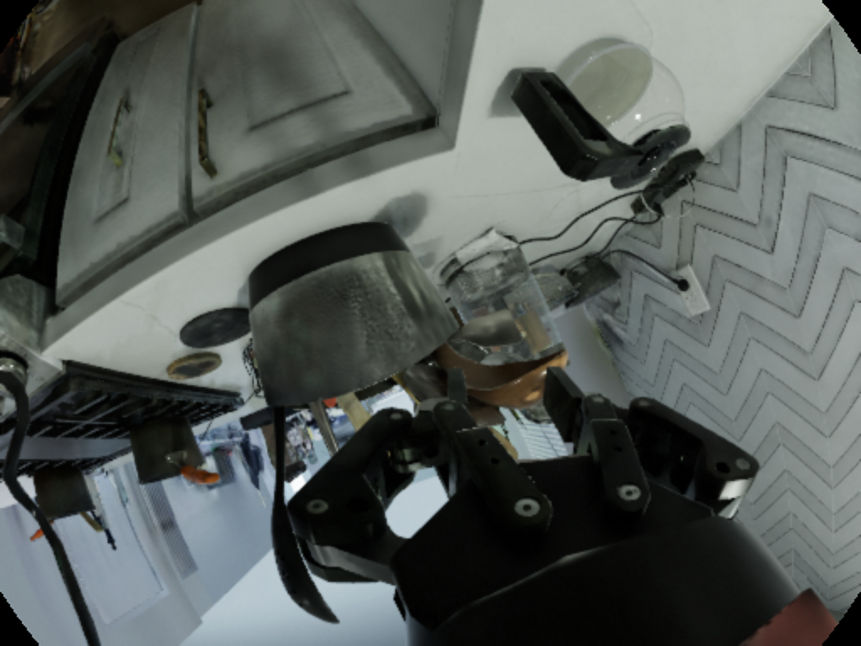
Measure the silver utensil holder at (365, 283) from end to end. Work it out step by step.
Real size ~ 18.6 cm
Endpoints: (254, 345), (433, 285)
Size in pixels = sqrt((433 - 254)**2 + (345 - 285)**2) = 189 px
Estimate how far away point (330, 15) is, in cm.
37.4
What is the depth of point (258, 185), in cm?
30.9
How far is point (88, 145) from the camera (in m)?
0.30
